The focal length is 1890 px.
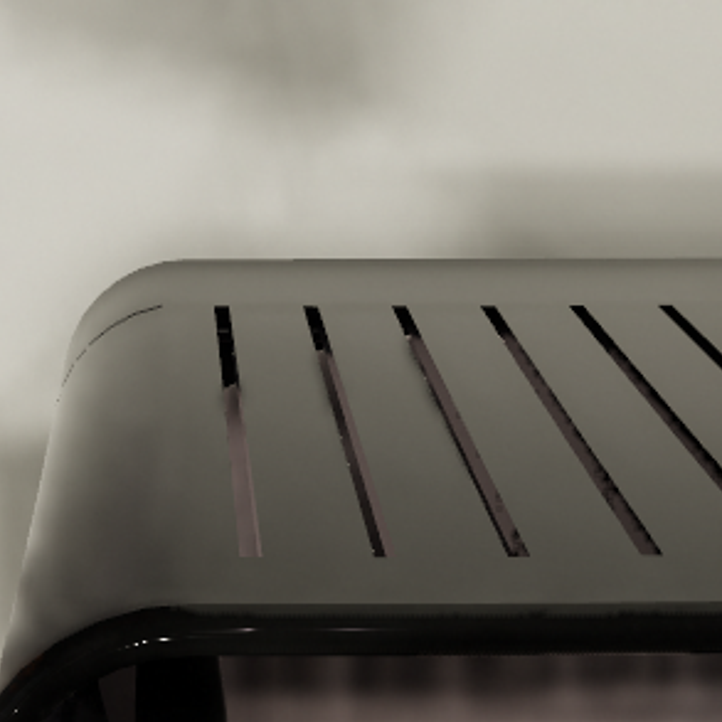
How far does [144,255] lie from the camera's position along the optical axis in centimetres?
23.4

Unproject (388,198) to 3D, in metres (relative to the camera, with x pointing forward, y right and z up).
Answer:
(0.235, 0.003, 0.020)

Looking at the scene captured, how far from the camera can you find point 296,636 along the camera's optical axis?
0.13 meters

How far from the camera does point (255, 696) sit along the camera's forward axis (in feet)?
0.55

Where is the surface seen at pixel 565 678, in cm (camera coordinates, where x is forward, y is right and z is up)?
(16.8, 1.8, -2.8)

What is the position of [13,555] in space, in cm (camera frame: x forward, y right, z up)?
(24.2, -4.5, -2.5)

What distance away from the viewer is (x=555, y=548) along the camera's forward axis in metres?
0.14

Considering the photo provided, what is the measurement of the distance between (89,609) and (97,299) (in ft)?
0.33

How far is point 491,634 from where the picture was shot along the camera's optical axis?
0.13 metres

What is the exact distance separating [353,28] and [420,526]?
0.10 metres

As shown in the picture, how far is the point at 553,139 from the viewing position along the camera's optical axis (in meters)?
0.24

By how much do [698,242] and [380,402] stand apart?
0.08m

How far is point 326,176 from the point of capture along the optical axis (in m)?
0.23

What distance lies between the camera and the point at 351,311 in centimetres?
21.0

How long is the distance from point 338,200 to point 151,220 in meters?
0.02

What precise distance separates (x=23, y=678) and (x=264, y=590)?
0.72 inches

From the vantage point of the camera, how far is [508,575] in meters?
0.14
